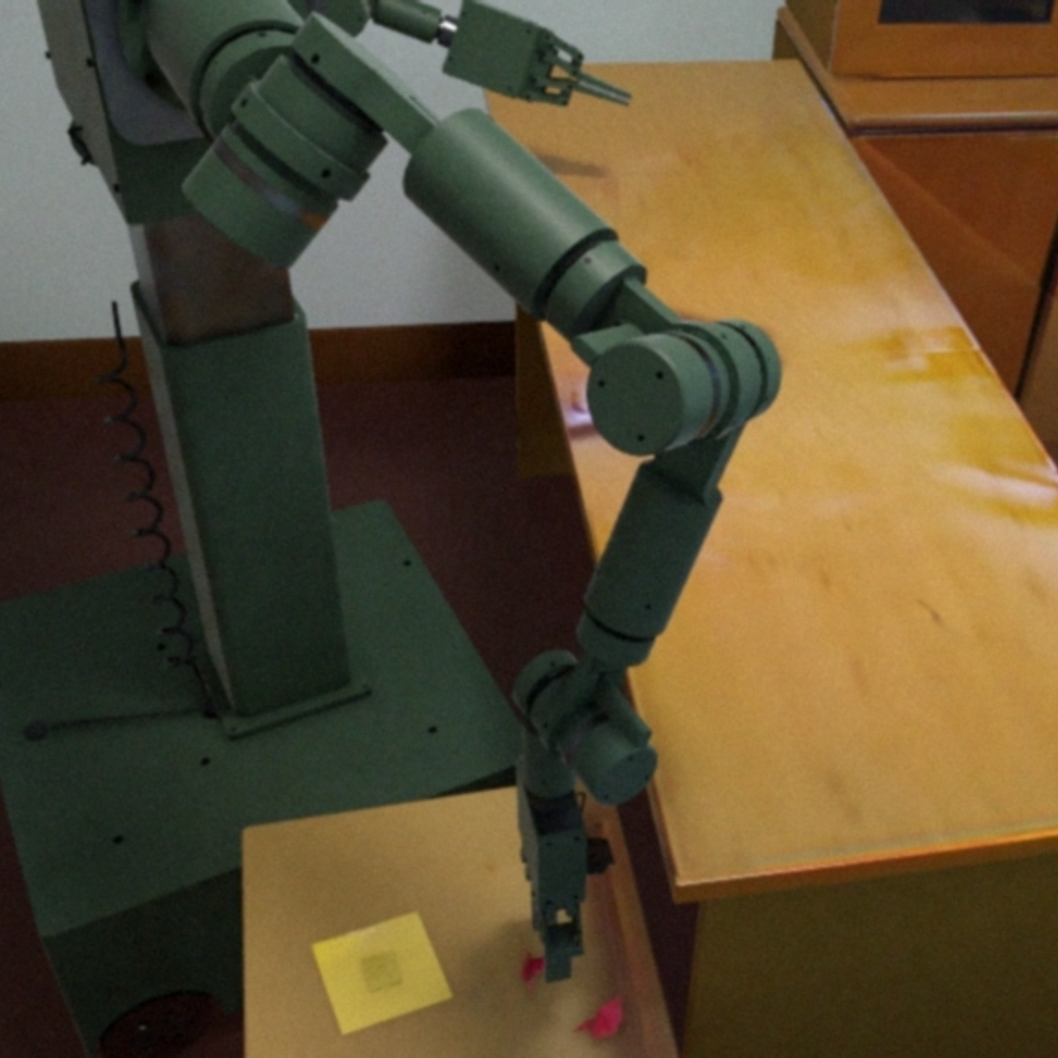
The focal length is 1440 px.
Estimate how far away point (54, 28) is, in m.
1.295
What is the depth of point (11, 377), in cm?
267.3
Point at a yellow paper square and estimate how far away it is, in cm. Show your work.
Pixel: (335, 968)
Opposite edges: (327, 989), (435, 953)
Apparent size = √((435 - 327)² + (989 - 953)²) = 114 px
True size ≈ 10.0 cm
Depth = focal length · true size / apparent size = 1440 · 10.0 / 114 = 126.3 cm
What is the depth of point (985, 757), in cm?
121.0
